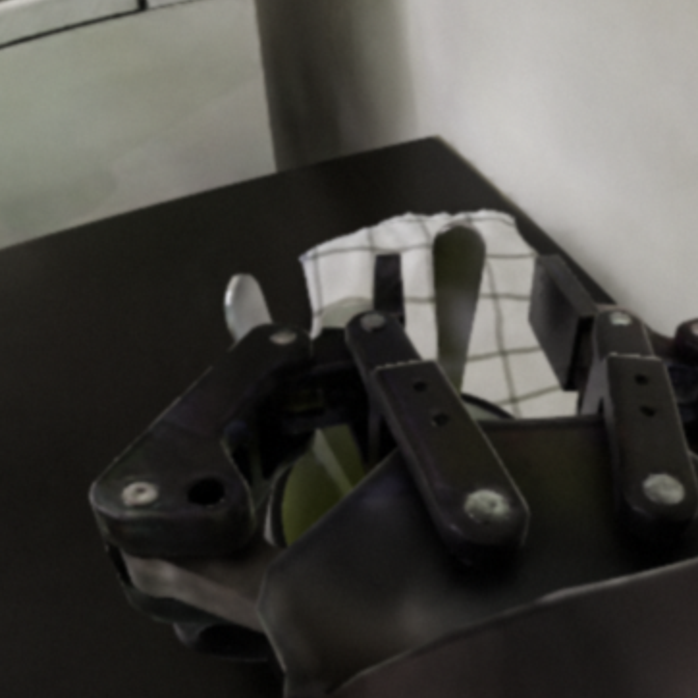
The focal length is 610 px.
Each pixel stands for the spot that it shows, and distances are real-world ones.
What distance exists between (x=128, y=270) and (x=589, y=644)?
1.437ft

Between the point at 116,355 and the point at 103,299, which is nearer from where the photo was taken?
the point at 116,355

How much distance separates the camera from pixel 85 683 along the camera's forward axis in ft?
0.768

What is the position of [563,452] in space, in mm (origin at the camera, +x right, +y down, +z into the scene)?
(34, 17, 94)

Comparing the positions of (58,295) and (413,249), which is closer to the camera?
(413,249)

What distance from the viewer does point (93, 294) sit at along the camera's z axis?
0.415m

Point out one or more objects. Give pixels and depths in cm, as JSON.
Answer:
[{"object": "spoon", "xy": [465, 251], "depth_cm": 16.0}]

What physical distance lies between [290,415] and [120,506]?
1.96 inches

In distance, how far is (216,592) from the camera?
0.270 feet

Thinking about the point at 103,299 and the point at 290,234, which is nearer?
the point at 103,299

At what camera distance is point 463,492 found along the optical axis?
0.079 meters

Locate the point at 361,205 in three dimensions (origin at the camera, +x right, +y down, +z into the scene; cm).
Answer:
(1.0, -11.3, 47.2)

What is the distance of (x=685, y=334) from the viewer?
0.389ft

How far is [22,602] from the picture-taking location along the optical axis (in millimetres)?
259

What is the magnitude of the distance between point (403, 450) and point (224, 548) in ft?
0.099

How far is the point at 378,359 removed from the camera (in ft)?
0.374

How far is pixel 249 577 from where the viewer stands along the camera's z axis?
3.23 inches
